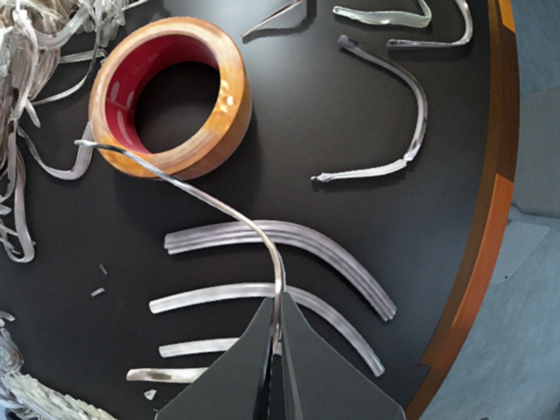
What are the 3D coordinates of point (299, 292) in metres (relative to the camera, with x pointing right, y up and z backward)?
(0.014, -0.057, -0.179)

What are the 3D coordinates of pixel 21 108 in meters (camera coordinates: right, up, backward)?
(-0.210, 0.082, -0.135)

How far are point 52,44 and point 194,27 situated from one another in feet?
0.428

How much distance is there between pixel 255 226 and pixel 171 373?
0.297 feet

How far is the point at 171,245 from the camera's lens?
17.2 centimetres

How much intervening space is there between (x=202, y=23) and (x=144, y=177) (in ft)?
0.316

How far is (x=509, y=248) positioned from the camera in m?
0.501

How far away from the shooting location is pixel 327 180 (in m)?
0.169

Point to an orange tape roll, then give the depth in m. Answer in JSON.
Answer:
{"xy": [185, 41], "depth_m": 0.137}

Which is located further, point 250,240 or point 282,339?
point 250,240

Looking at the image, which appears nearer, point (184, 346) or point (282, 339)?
point (282, 339)

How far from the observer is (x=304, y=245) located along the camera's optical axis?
17.3cm

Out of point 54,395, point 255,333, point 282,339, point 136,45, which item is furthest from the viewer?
point 54,395

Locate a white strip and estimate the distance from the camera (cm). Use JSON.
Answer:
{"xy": [199, 194], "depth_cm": 10.4}

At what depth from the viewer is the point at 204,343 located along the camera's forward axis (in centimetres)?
18.2

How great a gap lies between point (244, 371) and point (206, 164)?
0.386 feet

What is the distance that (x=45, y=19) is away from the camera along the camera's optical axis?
0.392ft

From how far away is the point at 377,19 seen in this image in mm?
160

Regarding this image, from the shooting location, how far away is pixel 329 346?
6.4cm
